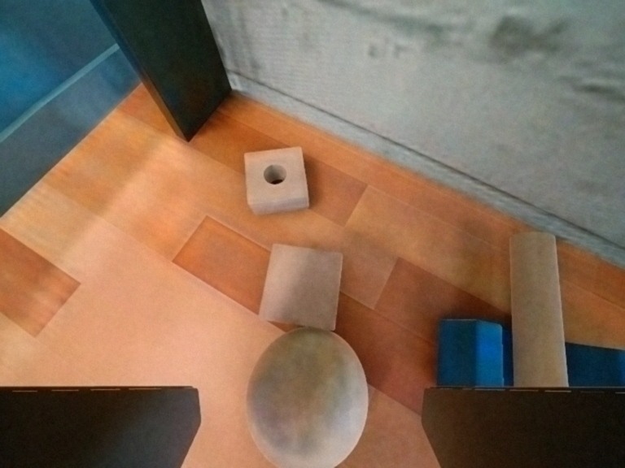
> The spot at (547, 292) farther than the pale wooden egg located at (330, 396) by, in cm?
2.4 cm
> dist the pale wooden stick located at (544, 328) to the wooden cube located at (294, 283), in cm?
9.5 cm
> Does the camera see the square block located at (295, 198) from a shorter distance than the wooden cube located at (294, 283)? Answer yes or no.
no
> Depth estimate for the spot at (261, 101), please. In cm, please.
16.1 cm
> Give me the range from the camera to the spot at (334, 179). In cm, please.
14.5 cm
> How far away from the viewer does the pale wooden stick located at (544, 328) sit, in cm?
9.5 cm
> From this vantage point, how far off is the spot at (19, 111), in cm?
17.2 cm
